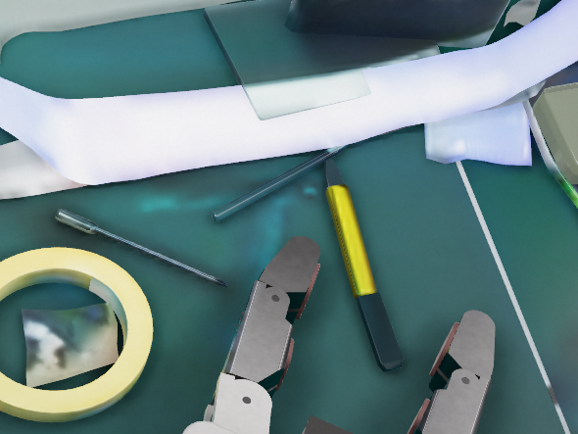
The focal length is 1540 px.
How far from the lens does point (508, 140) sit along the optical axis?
103.3cm

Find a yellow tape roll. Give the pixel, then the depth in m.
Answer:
(120,374), 0.890 m

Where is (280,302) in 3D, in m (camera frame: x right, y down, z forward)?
(-0.005, 0.049, 0.888)

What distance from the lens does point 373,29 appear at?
1036 mm

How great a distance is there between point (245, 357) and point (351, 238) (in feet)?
0.498

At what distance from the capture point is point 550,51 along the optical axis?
3.291ft

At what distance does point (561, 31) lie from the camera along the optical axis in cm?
100.2

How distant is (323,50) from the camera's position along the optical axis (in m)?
1.031

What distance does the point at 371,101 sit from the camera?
3.349ft

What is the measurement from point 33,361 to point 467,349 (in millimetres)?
255

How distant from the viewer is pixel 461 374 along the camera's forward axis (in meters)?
0.889

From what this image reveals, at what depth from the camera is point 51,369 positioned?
89.8 cm

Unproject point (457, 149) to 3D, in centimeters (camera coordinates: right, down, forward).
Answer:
(11.2, -4.5, 102.4)

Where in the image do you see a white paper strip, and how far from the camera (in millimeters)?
[138, 139], 977 millimeters

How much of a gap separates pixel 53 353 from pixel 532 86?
0.374 meters

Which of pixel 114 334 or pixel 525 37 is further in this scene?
pixel 525 37

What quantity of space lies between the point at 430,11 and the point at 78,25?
0.233 metres
